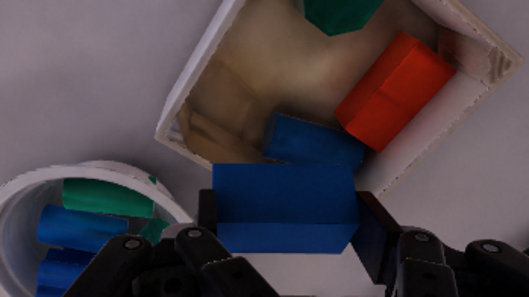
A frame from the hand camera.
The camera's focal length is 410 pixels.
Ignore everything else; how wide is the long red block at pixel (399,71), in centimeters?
4 centimeters
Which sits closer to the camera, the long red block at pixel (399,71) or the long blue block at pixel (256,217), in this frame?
the long blue block
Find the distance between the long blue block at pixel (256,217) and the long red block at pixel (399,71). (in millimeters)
134 millimeters
